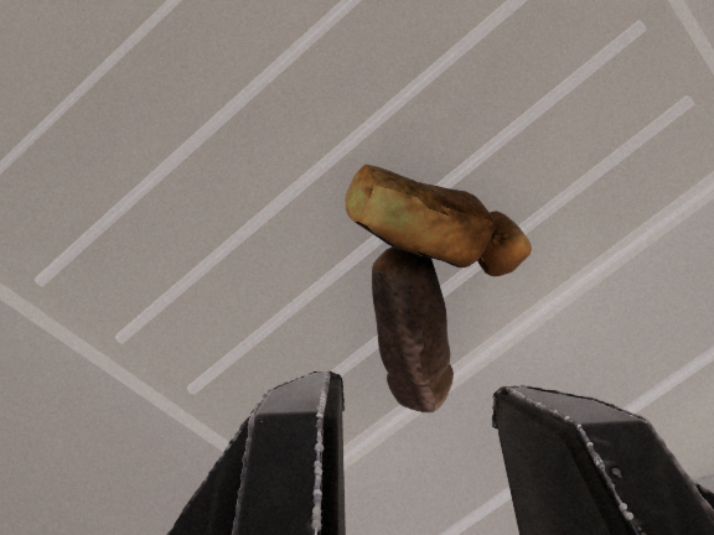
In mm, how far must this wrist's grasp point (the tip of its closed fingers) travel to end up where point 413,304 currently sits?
14

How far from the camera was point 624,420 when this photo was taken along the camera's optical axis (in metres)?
0.077

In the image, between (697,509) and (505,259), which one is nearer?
(697,509)

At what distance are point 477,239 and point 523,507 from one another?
33 mm

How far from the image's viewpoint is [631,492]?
6.8 cm

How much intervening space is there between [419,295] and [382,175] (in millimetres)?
17

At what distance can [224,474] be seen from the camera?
0.080m

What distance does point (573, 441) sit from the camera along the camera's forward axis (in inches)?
2.97

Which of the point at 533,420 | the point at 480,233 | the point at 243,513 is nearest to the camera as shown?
the point at 243,513

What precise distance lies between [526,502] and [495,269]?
0.032 meters

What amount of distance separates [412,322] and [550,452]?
1.43 inches

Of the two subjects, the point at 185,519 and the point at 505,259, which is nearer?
the point at 185,519

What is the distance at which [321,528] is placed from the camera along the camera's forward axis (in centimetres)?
6.5

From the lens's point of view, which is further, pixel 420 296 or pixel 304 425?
pixel 420 296

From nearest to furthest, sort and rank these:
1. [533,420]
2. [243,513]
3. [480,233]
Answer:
[243,513] → [533,420] → [480,233]

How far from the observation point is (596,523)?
0.068 metres

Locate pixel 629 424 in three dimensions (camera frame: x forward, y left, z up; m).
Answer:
(0.076, -0.023, -0.014)

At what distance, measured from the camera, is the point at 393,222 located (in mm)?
106

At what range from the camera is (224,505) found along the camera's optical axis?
0.076 meters

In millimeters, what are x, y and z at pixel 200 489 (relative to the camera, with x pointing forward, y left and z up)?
(78, 14, -20)

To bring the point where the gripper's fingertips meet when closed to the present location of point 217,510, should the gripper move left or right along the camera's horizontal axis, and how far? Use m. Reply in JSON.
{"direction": "left", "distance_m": 0.019}

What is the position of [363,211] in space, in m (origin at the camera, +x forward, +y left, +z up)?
(0.106, -0.001, 0.007)

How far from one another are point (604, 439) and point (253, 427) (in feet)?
0.098

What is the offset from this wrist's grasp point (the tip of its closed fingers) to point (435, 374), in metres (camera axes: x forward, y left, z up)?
(0.012, -0.004, 0.004)

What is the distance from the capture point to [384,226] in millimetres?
107

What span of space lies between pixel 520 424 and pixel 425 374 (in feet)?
0.088
